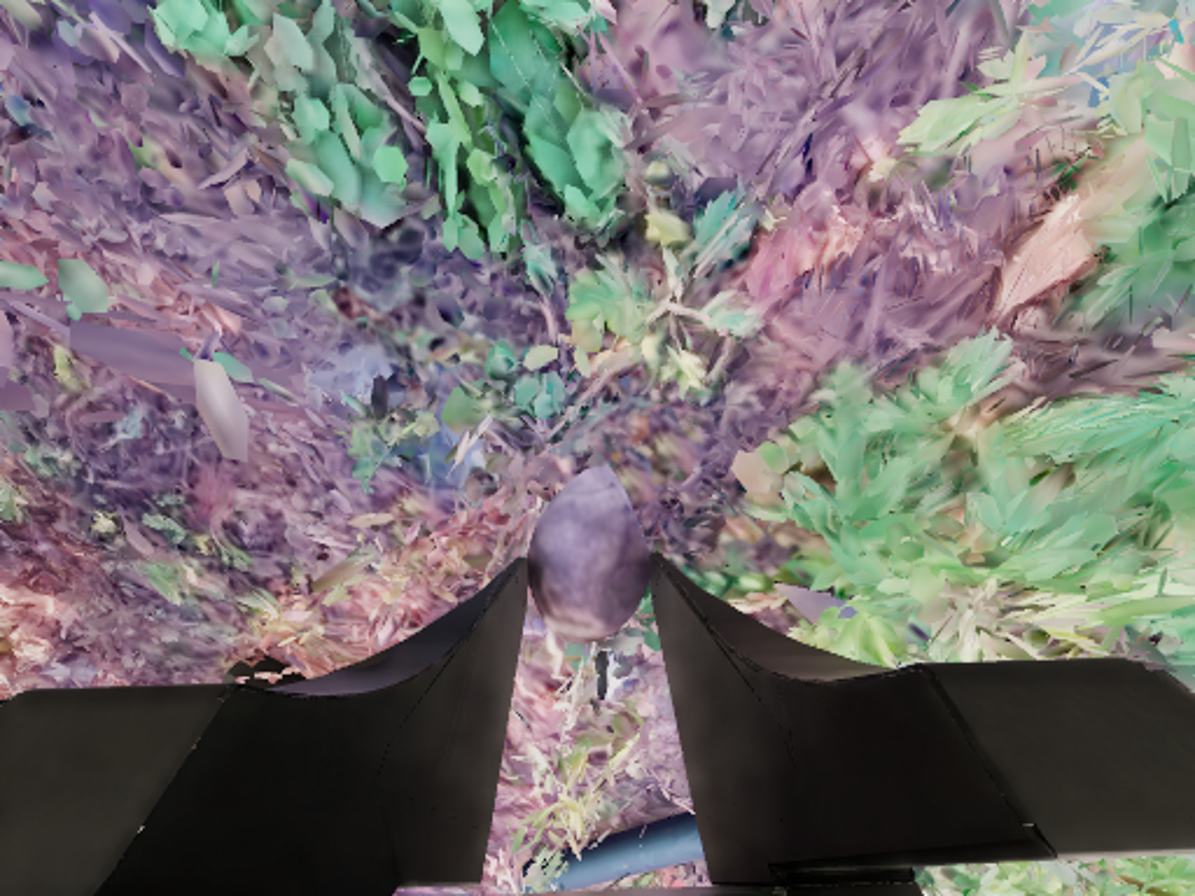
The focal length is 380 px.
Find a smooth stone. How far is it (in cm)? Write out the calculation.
Position in the image: (591, 544)
Edges: (557, 495), (616, 632)
Size in the image = sqrt((616 - 557)**2 + (632 - 495)**2) = 149 px
Actual size ~ 5.3 cm
Distance from the camera = focal length * actual size / size in the image = 380 * 5.3 / 149 = 13.5 cm
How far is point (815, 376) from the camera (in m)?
0.171
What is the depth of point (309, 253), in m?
0.195
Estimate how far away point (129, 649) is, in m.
0.329
